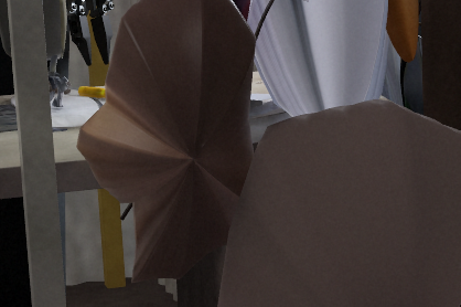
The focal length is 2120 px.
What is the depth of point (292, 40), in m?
2.30
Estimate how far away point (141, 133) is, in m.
1.99
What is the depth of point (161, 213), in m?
2.04
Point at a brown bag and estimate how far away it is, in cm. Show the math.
Position in the image: (199, 151)
Edge pixels: (78, 133), (251, 137)
Size in the image = sqrt((251 - 78)^2 + (137 - 133)^2) = 173 px
True size ≈ 16.7 cm
Distance from the camera = focal length * true size / size in the image = 2120 * 16.7 / 173 = 204.6 cm
